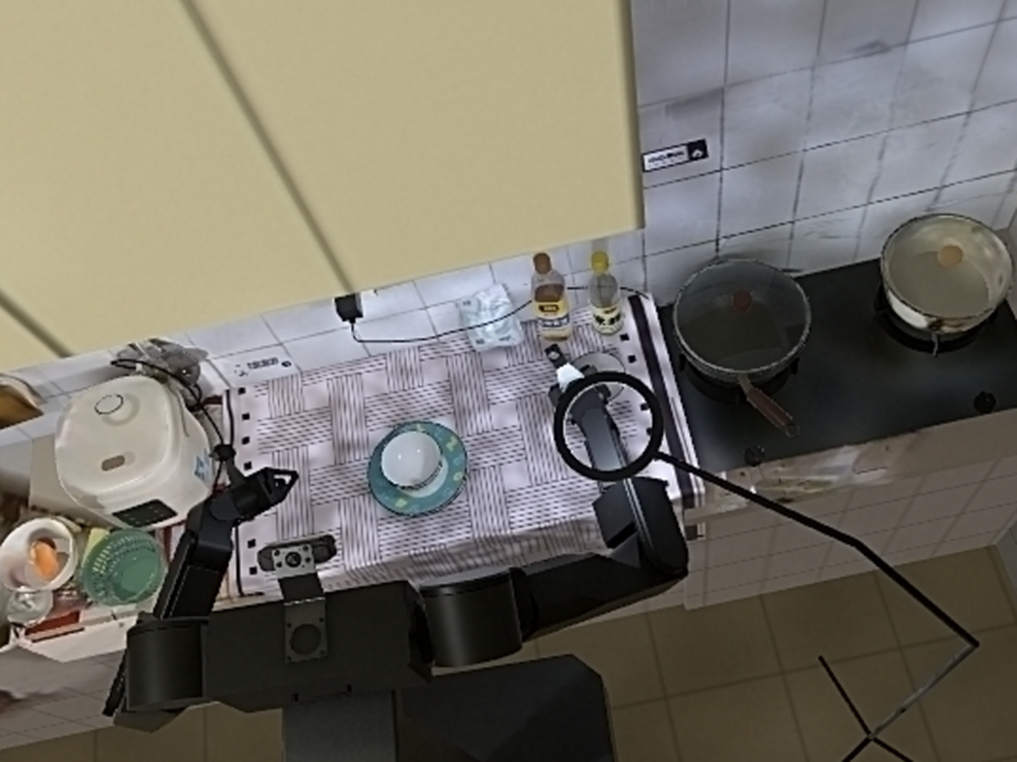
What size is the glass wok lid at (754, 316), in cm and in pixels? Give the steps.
Real size ≈ 25.7 cm
Opposite edges: (672, 316), (808, 316)
Apparent size = 808 - 672 = 136 px
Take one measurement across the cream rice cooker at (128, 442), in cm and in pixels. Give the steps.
Real size ≈ 29.8 cm
Opposite edges: (108, 382), (157, 529)
Apparent size = sqrt((157 - 108)^2 + (529 - 382)^2) = 155 px
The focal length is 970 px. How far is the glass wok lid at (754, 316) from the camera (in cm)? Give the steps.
Distance = focal length * real size / apparent size = 970 * 25.7 / 136 = 183.3 cm
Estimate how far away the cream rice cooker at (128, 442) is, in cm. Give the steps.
Distance = focal length * real size / apparent size = 970 * 29.8 / 155 = 186.5 cm
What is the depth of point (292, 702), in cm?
124.1
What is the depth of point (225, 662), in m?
1.221
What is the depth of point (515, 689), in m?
2.275
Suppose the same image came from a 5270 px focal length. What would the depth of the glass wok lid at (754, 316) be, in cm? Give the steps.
Distance = focal length * real size / apparent size = 5270 * 25.7 / 136 = 995.9 cm
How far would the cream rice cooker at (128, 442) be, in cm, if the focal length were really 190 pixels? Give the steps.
Distance = focal length * real size / apparent size = 190 * 29.8 / 155 = 36.5 cm
